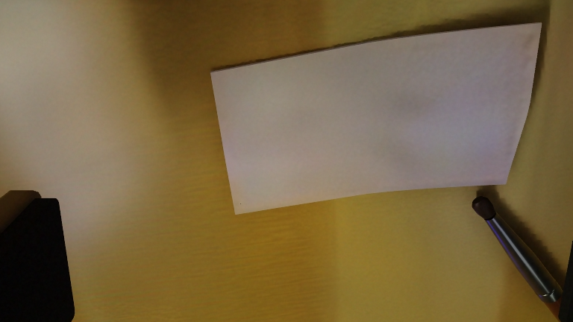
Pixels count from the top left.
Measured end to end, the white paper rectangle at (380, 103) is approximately 6.2 centimetres.
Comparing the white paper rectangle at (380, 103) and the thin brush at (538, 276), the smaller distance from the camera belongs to the white paper rectangle.
